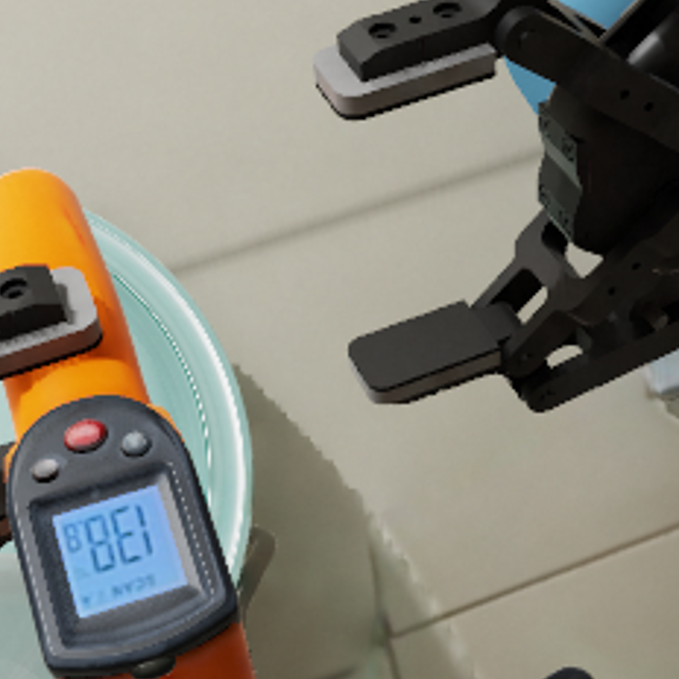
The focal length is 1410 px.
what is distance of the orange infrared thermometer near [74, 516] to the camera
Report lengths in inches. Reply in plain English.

From where the picture was taken, the orange infrared thermometer near [74, 516] is about 10.8 inches away.

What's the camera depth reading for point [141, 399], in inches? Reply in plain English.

From the look of it, point [141, 399] is 11.7 inches from the camera.

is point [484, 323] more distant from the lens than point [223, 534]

No.

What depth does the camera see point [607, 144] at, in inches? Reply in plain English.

Seen from the camera, point [607, 144] lies at a depth of 14.0 inches.

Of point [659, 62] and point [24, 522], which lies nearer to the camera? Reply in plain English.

In the comparison between point [659, 62] and point [24, 522], the closer to the camera is point [24, 522].

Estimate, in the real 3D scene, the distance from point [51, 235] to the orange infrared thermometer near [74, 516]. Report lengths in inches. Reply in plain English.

The orange infrared thermometer near [74, 516] lies at a distance from point [51, 235] of about 3.1 inches.

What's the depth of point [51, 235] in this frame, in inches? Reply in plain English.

Point [51, 235] appears at a camera distance of 12.8 inches.

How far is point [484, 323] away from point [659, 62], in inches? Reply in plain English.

Point [659, 62] lies at a distance from point [484, 323] of about 3.4 inches.

